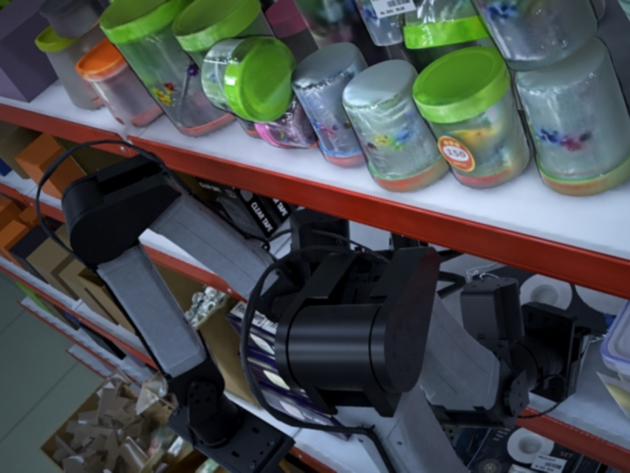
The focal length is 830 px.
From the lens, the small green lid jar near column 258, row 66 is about 86.1 cm away.
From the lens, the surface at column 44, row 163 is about 182.8 cm away.
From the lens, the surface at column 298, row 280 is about 106.5 cm away.
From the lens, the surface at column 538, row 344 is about 88.3 cm away.
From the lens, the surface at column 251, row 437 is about 109.9 cm away.
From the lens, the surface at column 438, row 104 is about 70.7 cm away.
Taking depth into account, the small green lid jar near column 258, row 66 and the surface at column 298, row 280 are 31.2 cm apart.
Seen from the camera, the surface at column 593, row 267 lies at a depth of 64.5 cm.
